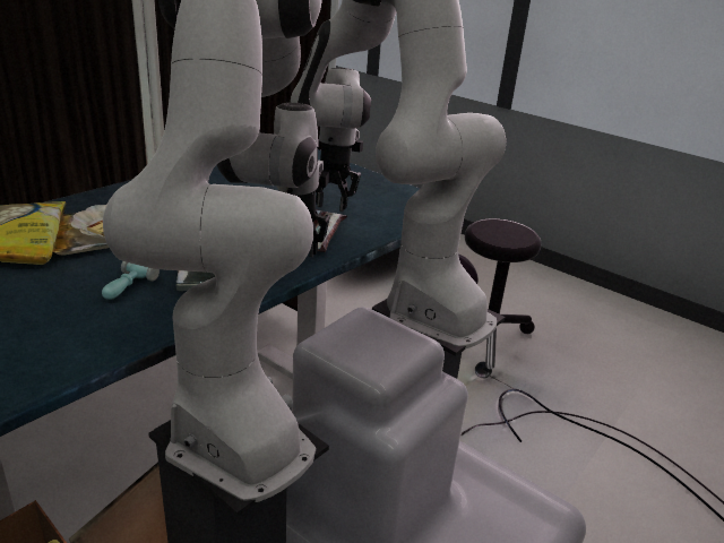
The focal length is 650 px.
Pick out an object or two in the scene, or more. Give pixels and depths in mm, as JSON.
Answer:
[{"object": "yellow food bag", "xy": [22, 222], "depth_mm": 1387}, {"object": "stool", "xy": [511, 236], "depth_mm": 2206}]

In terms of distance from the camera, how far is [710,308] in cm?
267.5

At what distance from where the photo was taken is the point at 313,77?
1392 millimetres

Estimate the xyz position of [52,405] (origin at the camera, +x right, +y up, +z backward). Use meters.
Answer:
(-0.484, -0.210, -1.020)

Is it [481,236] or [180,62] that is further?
[481,236]

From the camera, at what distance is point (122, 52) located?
1761mm

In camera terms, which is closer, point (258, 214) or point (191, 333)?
point (258, 214)

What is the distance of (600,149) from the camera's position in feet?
8.970

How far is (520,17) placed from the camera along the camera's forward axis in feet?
8.975

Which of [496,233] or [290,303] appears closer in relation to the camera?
[496,233]

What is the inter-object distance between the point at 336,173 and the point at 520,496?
0.857m

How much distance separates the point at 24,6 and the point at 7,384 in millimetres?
1040

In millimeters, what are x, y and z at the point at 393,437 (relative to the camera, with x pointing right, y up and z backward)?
(50, -268, -1053)

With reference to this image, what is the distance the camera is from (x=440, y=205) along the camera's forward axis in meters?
1.169

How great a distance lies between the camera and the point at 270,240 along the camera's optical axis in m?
0.770

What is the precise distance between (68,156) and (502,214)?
6.548ft

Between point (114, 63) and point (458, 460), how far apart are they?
1.357 m

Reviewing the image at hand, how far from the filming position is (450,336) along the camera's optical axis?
1216 mm
